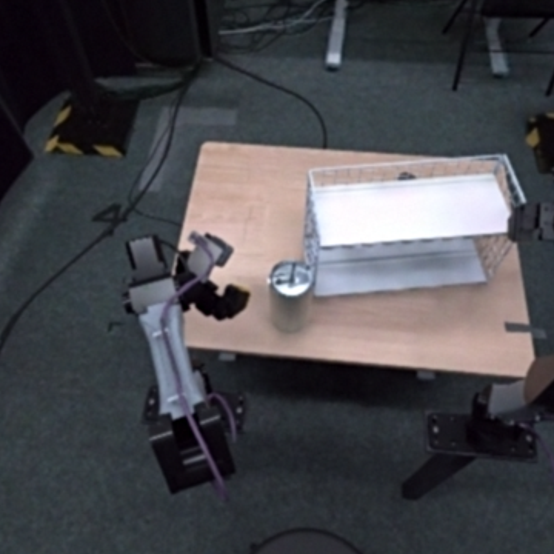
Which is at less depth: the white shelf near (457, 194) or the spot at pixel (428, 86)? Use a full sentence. The white shelf near (457, 194) and the spot at pixel (428, 86) differ in depth, and the closer of them is the white shelf near (457, 194).
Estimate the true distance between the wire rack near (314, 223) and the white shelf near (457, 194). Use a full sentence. The actual distance between the wire rack near (314, 223) and the white shelf near (457, 194) is close to 0.30 m.
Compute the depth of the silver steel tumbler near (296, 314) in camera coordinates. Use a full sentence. Relative to the camera, the silver steel tumbler near (296, 314) sits at a depth of 1.08 m.
